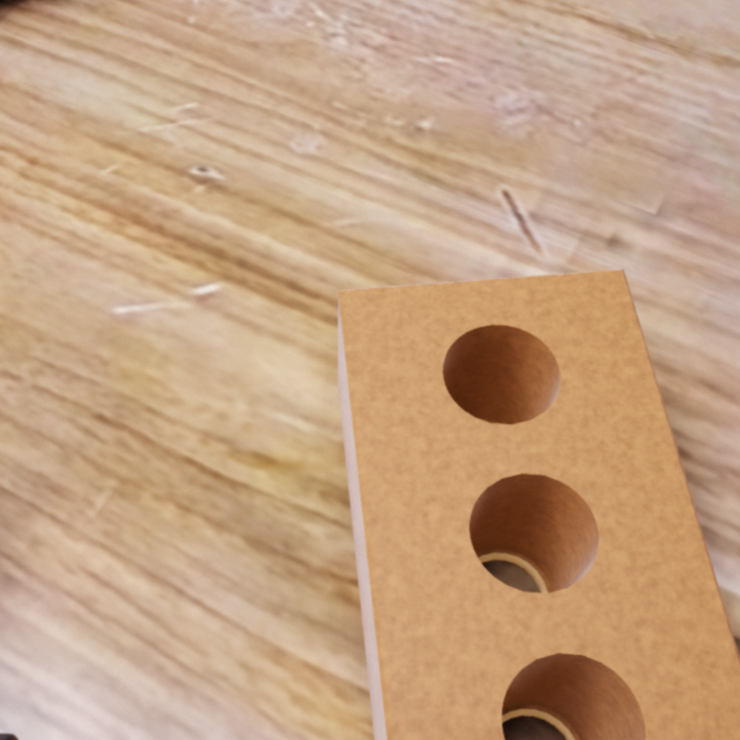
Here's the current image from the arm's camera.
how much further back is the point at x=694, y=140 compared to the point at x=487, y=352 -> 6.6 centimeters
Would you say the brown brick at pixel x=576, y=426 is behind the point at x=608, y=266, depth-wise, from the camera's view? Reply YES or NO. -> NO
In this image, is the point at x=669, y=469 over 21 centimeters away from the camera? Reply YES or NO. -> NO
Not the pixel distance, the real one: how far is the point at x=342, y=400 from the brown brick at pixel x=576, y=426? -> 4.7 centimeters
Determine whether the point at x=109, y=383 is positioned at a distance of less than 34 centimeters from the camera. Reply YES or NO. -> YES
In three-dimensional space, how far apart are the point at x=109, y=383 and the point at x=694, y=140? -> 15.3 centimeters
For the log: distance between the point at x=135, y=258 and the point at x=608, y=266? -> 10.8 centimeters
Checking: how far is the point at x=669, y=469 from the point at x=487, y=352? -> 3.9 centimeters
